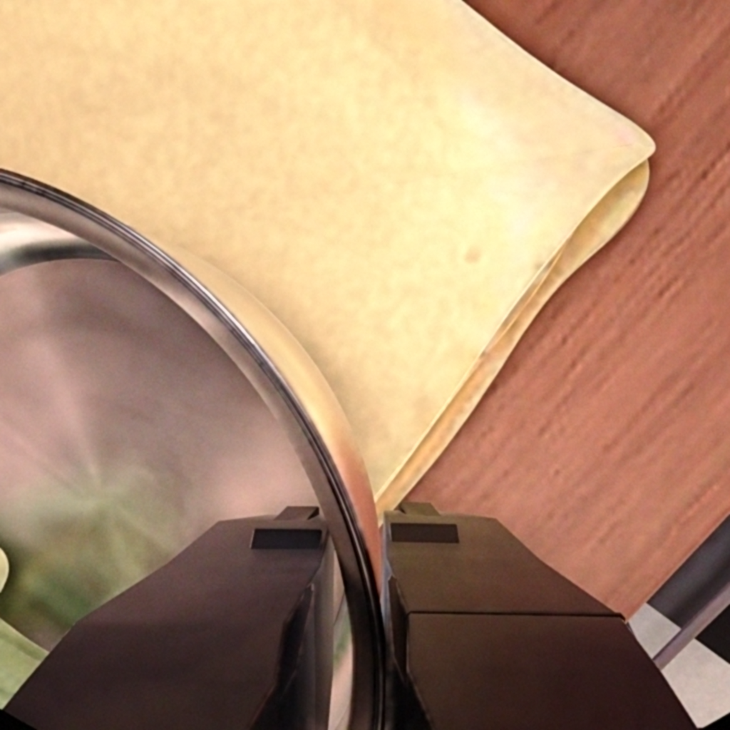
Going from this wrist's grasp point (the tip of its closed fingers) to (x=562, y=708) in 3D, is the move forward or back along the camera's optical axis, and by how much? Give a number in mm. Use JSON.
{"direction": "back", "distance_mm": 44}

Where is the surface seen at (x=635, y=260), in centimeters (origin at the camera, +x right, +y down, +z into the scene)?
(4.7, -1.8, 12.0)

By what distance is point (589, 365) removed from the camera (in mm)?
125

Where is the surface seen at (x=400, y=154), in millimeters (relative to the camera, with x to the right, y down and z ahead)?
(6, -34, 111)

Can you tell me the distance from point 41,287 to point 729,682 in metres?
1.046

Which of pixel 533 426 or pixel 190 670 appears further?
pixel 533 426

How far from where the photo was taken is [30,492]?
10.9 cm

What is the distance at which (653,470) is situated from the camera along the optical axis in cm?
12.8

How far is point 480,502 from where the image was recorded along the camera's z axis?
0.132m

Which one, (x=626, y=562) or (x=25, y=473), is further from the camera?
(x=626, y=562)

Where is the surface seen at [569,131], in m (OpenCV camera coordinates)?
(0.032, -0.036, 0.108)

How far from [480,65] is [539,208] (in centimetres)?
2.4

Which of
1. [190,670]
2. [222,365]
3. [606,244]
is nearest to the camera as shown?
[190,670]

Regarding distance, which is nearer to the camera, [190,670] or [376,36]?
[190,670]

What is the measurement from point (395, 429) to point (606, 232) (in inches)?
1.91

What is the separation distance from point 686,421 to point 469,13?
0.079m

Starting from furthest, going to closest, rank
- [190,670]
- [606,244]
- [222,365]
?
1. [606,244]
2. [222,365]
3. [190,670]

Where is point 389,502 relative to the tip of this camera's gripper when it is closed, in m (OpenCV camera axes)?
(0.005, 0.001, 0.047)

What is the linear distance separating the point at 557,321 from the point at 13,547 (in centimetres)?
9.8

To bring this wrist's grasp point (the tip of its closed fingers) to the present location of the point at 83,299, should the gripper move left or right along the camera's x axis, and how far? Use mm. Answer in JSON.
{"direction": "left", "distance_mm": 40}

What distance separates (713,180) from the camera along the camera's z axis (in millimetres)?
117

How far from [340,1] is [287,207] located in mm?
32

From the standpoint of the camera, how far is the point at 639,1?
112 millimetres

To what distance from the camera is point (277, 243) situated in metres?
0.116

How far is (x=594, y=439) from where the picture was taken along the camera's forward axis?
12.7cm

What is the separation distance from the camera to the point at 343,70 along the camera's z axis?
110 millimetres

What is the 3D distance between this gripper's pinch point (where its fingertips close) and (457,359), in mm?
46
